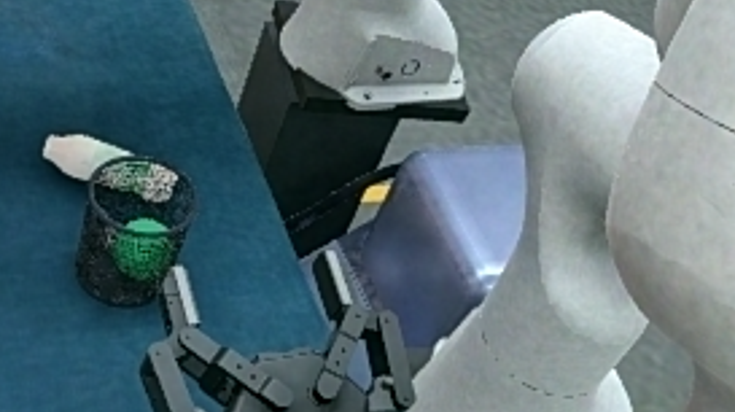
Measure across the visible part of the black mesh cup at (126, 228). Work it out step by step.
True size ≈ 8.4 cm
Edge pixels: (86, 211), (180, 252)
Apparent size = √((180 - 86)² + (252 - 211)²) = 103 px
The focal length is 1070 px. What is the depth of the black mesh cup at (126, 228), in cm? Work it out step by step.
Depth = focal length · true size / apparent size = 1070 · 8.4 / 103 = 87.3 cm
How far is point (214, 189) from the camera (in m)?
1.044
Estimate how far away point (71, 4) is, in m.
1.162
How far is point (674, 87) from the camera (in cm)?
35.8
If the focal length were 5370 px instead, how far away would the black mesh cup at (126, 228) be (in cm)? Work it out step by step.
Depth = focal length · true size / apparent size = 5370 · 8.4 / 103 = 437.9 cm
